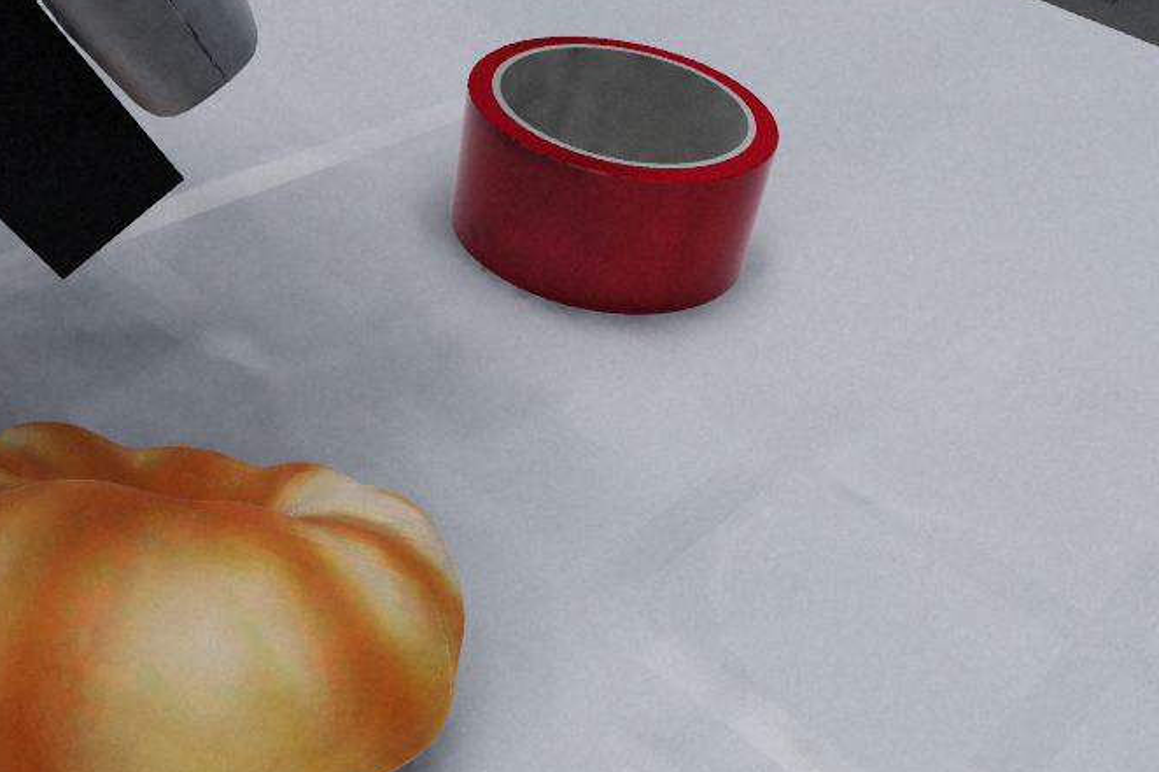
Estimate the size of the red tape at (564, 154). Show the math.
Real size ≈ 9.1 cm
Opposite edges: (460, 139), (757, 213)
Size in pixels = √((757 - 460)² + (213 - 139)²) = 306 px
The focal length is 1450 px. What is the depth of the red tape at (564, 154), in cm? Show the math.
Depth = focal length · real size / size in pixels = 1450 · 9.1 / 306 = 43.1 cm
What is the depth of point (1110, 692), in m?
0.33
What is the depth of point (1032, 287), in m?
0.48
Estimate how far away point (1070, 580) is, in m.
0.36
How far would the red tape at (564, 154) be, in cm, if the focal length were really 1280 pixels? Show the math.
Depth = focal length · real size / size in pixels = 1280 · 9.1 / 306 = 38.1 cm
